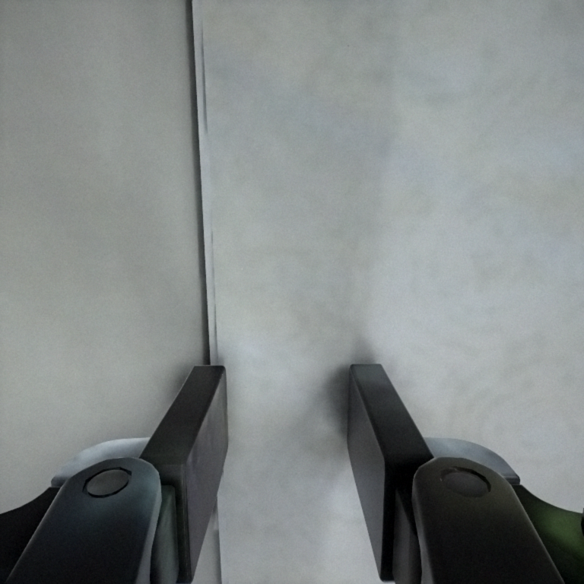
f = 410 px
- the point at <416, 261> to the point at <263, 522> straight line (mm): 74
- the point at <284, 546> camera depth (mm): 105
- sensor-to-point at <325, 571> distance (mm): 107
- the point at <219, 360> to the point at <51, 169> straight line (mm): 54
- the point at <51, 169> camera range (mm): 87
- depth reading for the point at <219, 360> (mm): 93
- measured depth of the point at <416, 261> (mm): 91
